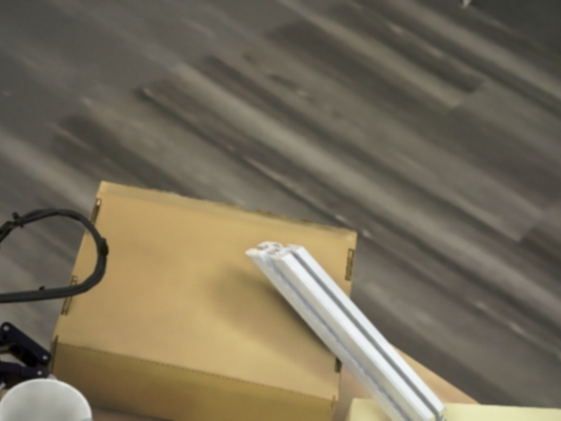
Question: How far is the silver metal rail seen at x=403, y=400 to pixel x=252, y=345? (Unit: meters)
Answer: About 0.17 metres

Question: Distance from pixel x=268, y=241 to pixel x=294, y=267? (Unit: meters)
Answer: About 0.11 metres

Question: Which of the silver metal rail seen at x=403, y=400 and pixel x=108, y=117 is at the front, depth-wise?
Answer: The silver metal rail seen at x=403, y=400

Question: Please compare pixel x=268, y=241 and pixel x=549, y=321 and say which is nearer to the camera.
Answer: Pixel x=268, y=241

Question: What's the z-distance of pixel x=252, y=345 from the camera? (Unit: meters)
Answer: About 1.56 metres

